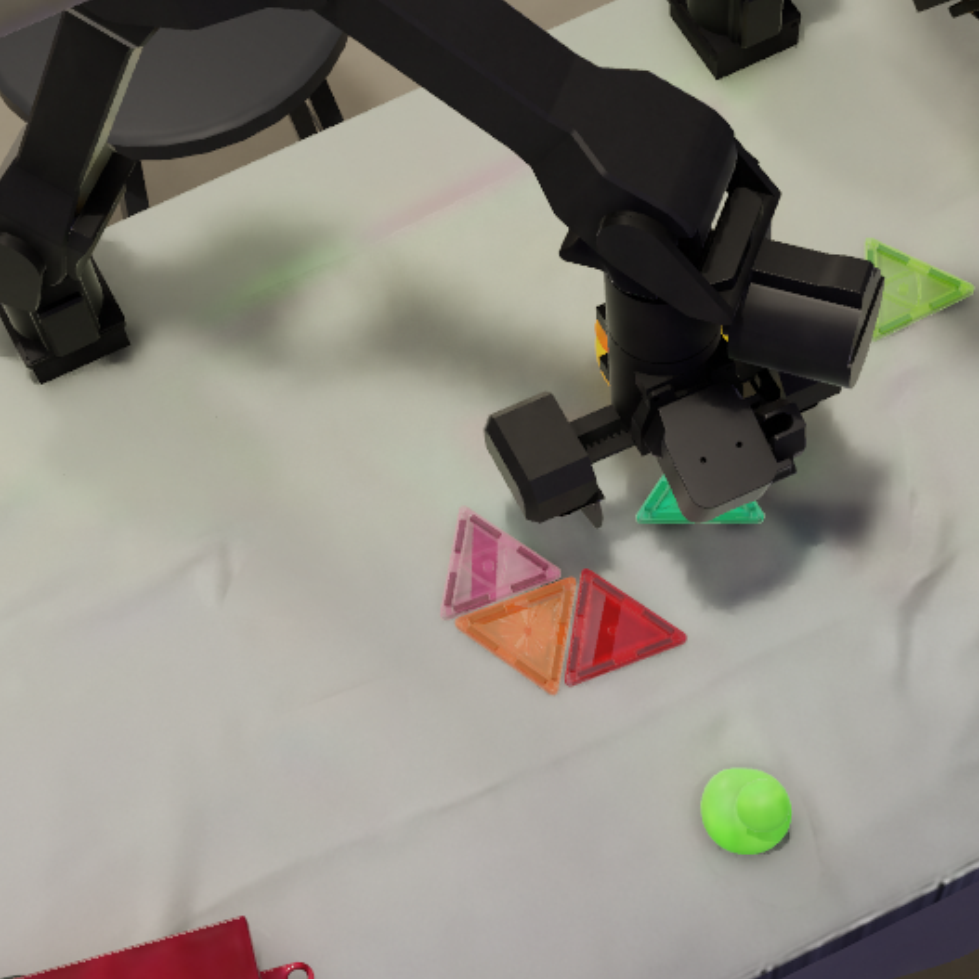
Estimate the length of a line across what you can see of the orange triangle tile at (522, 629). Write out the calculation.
Actual size ~ 6.4 cm
Endpoints: (456, 618), (568, 637)
Size in pixels = sqrt((568 - 456)**2 + (637 - 618)**2) = 114 px
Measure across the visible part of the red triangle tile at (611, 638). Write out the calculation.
Actual size ~ 5.6 cm
Endpoints: (583, 681), (637, 601)
Size in pixels = sqrt((637 - 583)**2 + (681 - 601)**2) = 97 px
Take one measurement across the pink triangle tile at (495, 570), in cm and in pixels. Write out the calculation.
Actual size ~ 5.9 cm
Endpoints: (449, 562), (553, 581)
Size in pixels = sqrt((553 - 449)**2 + (581 - 562)**2) = 106 px
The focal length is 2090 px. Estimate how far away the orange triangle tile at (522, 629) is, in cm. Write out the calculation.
Depth = focal length * actual size / size in pixels = 2090 * 6.4 / 114 = 117.3 cm
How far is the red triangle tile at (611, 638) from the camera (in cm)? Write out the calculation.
Depth = focal length * actual size / size in pixels = 2090 * 5.6 / 97 = 120.7 cm
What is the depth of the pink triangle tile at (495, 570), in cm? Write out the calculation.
Depth = focal length * actual size / size in pixels = 2090 * 5.9 / 106 = 116.3 cm
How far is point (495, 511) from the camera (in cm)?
119.6
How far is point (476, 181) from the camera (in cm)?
128.9
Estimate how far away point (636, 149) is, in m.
0.91
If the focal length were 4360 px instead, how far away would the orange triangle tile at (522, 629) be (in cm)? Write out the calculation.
Depth = focal length * actual size / size in pixels = 4360 * 6.4 / 114 = 244.8 cm
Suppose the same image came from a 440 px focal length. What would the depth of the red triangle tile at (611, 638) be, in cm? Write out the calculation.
Depth = focal length * actual size / size in pixels = 440 * 5.6 / 97 = 25.4 cm
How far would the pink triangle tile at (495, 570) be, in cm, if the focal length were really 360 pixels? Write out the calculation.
Depth = focal length * actual size / size in pixels = 360 * 5.9 / 106 = 20.0 cm
